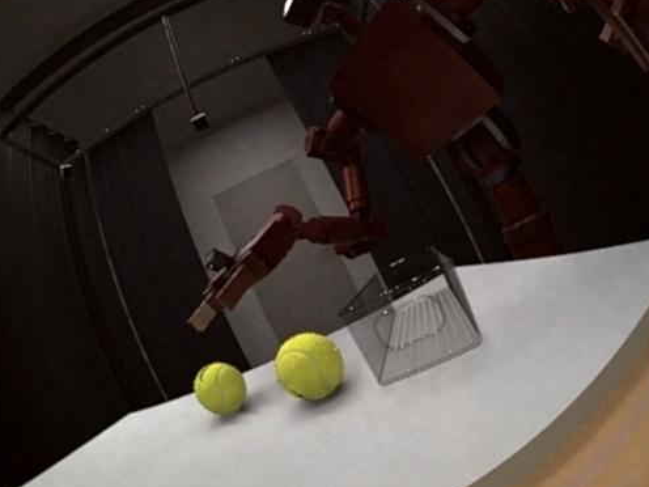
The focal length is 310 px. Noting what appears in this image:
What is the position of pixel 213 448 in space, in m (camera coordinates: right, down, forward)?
(-0.106, 0.197, 0.235)

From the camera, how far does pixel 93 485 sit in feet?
0.624

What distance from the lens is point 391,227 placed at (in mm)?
2135

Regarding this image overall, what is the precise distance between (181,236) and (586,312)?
2.288 metres

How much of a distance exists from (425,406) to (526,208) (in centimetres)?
61.2

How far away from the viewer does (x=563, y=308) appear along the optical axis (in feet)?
0.579

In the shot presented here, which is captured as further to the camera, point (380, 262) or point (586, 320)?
point (380, 262)

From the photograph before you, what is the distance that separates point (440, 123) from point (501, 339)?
55.1 centimetres

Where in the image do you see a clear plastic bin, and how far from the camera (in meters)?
[390, 341], 0.331 meters

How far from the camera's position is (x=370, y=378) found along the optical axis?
0.865 feet

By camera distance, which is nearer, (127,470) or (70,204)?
(127,470)

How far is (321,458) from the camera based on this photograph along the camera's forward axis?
161 mm

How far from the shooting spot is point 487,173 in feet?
2.063

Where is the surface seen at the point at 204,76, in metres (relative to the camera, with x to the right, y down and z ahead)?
(-0.699, -0.973, 1.510)

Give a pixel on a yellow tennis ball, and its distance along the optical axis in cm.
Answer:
[208,388], 30.8 cm

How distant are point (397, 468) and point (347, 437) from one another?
0.196ft

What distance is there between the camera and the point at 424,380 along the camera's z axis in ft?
0.680

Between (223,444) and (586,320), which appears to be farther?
(223,444)

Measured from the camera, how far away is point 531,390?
4.79 inches
